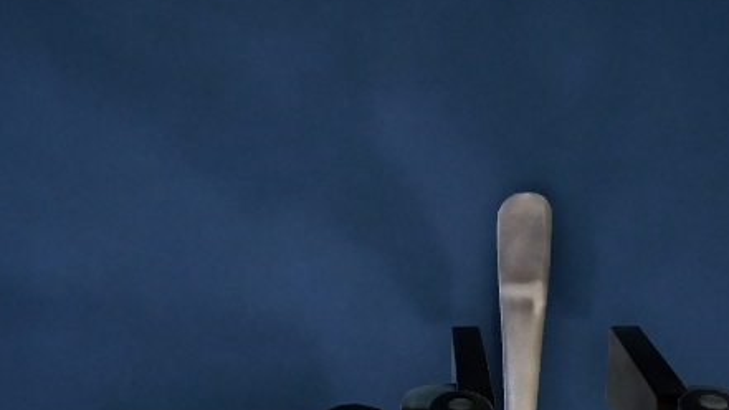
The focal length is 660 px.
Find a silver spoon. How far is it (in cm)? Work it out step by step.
Location: (523, 303)
Edges: (501, 322), (543, 322)
Size in pixels = 543 - 501 = 42 px
Physical size ≈ 1.1 cm
Distance from the camera = focal length · physical size / size in pixels = 660 · 1.1 / 42 = 17.3 cm
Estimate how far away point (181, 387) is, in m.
0.19
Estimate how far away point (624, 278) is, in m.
0.18
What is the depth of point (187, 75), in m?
0.16
